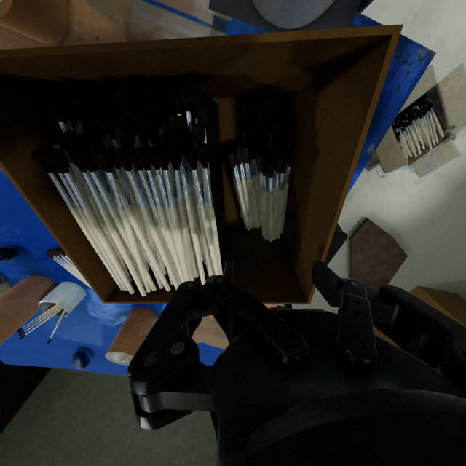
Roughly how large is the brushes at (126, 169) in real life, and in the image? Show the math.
True size ≈ 21.1 cm
Opposite edges: (121, 86), (134, 281)
Size in the image = √((134 - 121)² + (281 - 86)²) = 195 px
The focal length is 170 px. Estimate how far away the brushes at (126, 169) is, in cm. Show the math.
Distance = focal length × true size / size in the image = 170 × 21.1 / 195 = 18.4 cm
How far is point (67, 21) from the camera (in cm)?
23.7
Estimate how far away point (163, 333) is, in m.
0.070
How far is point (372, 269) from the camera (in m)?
1.423
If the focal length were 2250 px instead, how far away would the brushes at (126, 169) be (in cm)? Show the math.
Distance = focal length × true size / size in the image = 2250 × 21.1 / 195 = 243.5 cm
